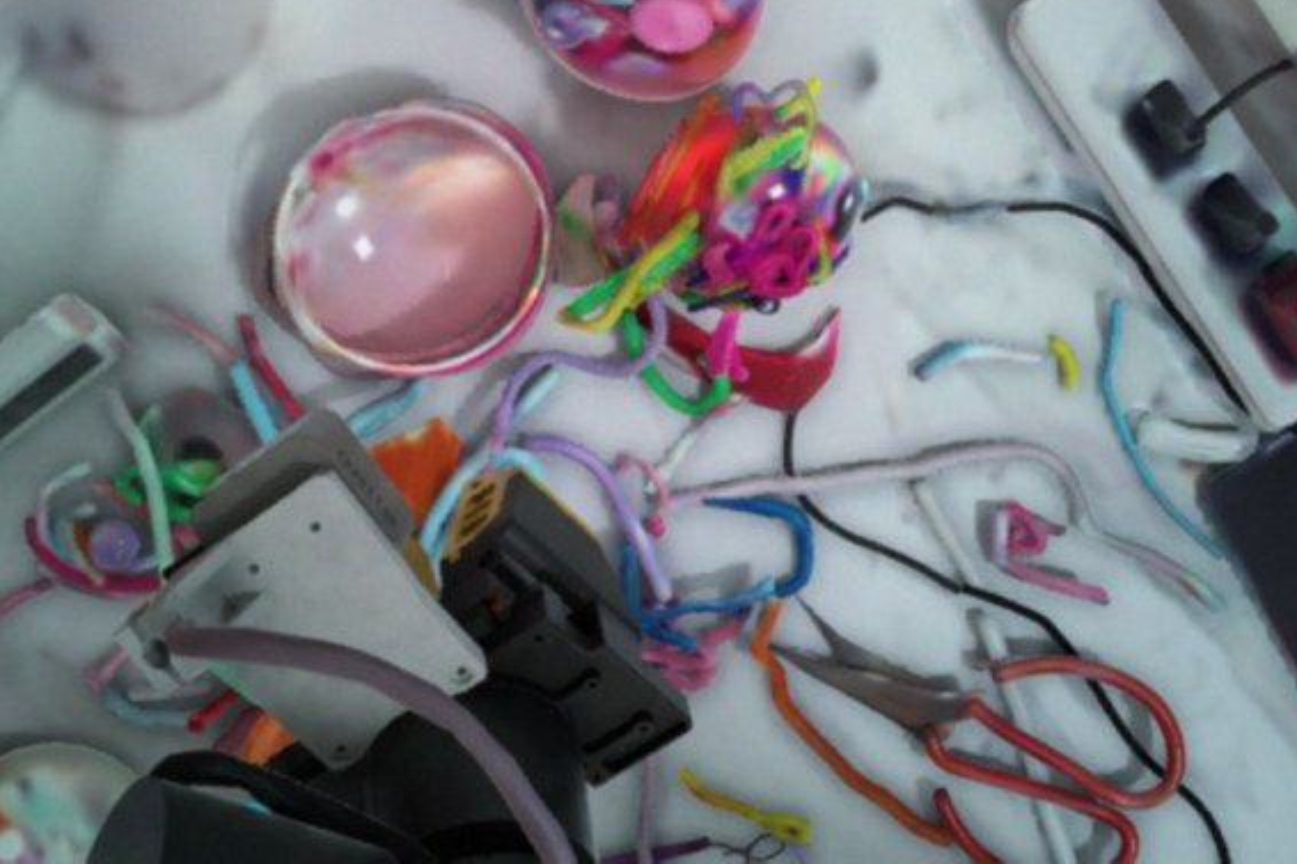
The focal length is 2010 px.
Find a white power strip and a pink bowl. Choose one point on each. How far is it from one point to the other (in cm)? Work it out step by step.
White power strip: at (1078, 69), depth ≈ 75.2 cm
Pink bowl: at (379, 271), depth ≈ 79.7 cm
Offset across the image ≈ 27.4 cm
Depth offset = 79.7 - 75.2 = 4.5 cm
Total distance = √(offset across the image² + depth offset²) = √(27.4² + 4.5²) = 27.8 cm
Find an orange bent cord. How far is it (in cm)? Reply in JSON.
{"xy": [757, 642], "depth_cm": 77.6}
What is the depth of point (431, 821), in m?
0.481
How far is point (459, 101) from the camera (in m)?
0.757
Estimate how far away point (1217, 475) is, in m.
0.779
